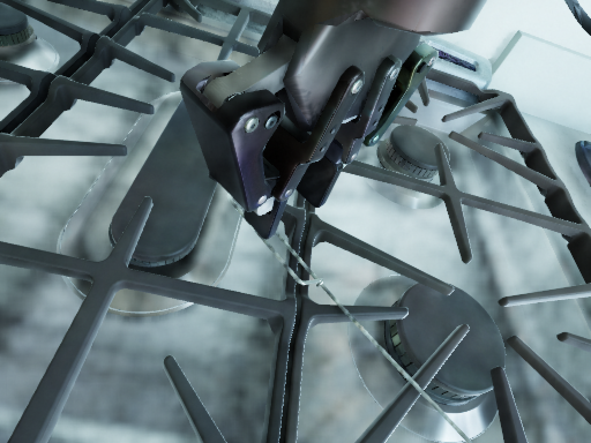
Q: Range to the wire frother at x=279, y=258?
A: Roughly 21.0 cm
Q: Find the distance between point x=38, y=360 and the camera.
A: Roughly 22.6 cm
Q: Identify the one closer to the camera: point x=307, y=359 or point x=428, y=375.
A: Point x=428, y=375
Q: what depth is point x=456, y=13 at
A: Roughly 10.3 cm
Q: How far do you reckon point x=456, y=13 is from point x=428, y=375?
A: Roughly 18.3 cm
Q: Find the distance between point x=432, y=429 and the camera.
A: Roughly 25.9 cm
